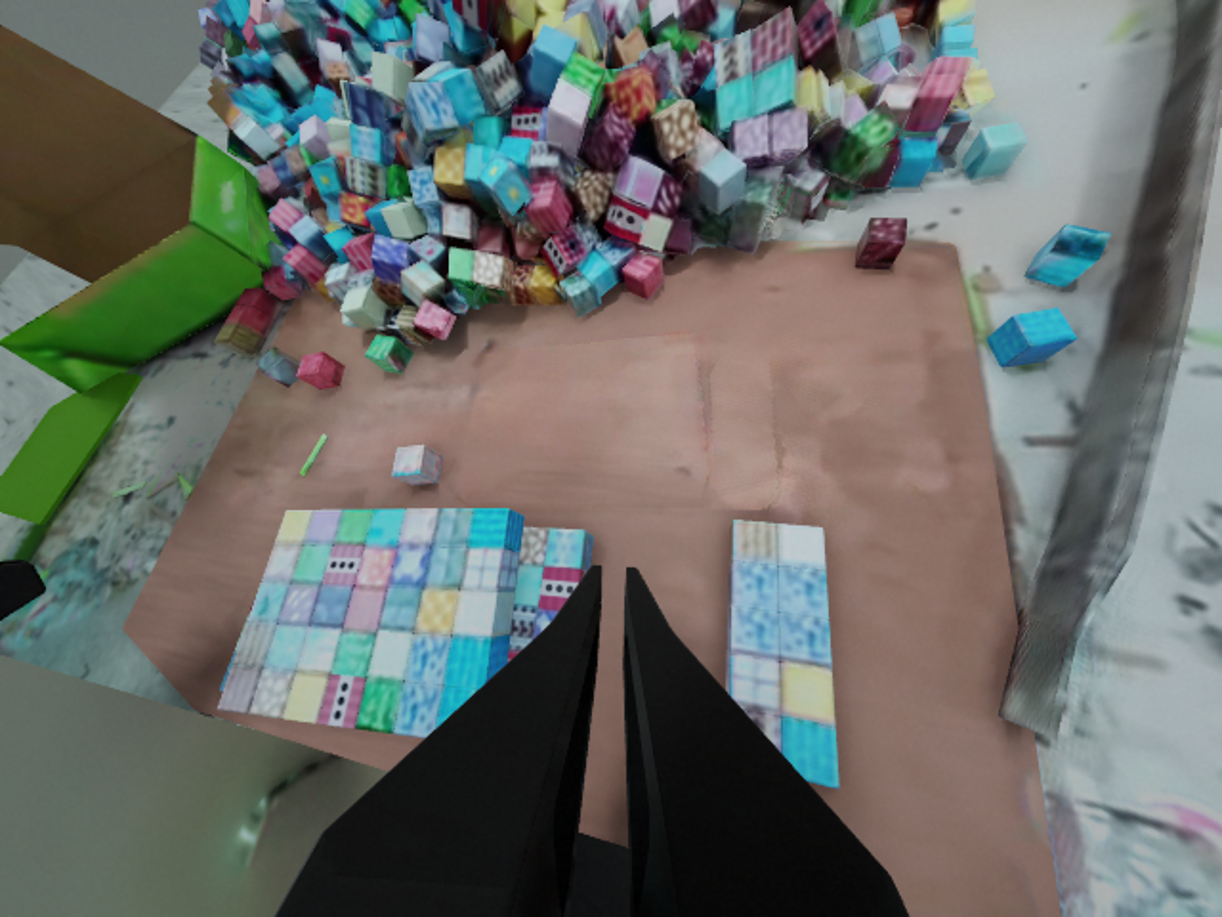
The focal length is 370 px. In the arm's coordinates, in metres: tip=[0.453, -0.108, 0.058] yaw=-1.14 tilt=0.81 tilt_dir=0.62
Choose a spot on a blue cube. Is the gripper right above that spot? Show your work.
Blue cube: pixel (921, 153)
Spot straight below the gripper: (649, 588)
Gap right in the picture ≈ 0.178 m
Gap up in the picture ≈ 0.276 m
Picture right, in the arm's axes = (cos(yaw), sin(yaw)) = (cos(-1.14), sin(-1.14)) = (0.418, -0.909)
Picture up, in the arm's axes = (-sin(yaw), cos(yaw)) = (0.909, 0.418)
Move = gap right × picture right + gap up × picture up = 0.178 × (0.418, -0.909) + 0.276 × (0.909, 0.418) = (0.325, -0.046) m
Target = tip + move = (0.453, -0.108) + (0.325, -0.046) = (0.778, -0.154) m
Distance to move = √(0.325² + (-0.046)²) = 0.328 m
Lined up (within 0.02 m)? 0.328 ≥ 0.02, so no
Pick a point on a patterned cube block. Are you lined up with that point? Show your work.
Patterned cube block: pixel (350, 637)
Spot straight below the gripper: (649, 588)
Gap right in the picture ≈ -0.141 m
Gap up in the picture ≈ -0.030 m
Picture right, in the arm's axes = (cos(yaw), sin(yaw)) = (cos(-1.14), sin(-1.14)) = (0.418, -0.909)
Picture up, in the arm's axes = (-sin(yaw), cos(yaw)) = (0.909, 0.418)
Move = gap right × picture right + gap up × picture up = -0.141 × (0.418, -0.909) + (-0.030) × (0.909, 0.418) = (-0.086, 0.116) m
Target = tip + move = (0.453, -0.108) + (-0.086, 0.116) = (0.367, 0.008) m
Distance to move = √((-0.086)² + 0.116²) = 0.144 m
Lined up (within 0.02 m)? 0.144 ≥ 0.02, so no
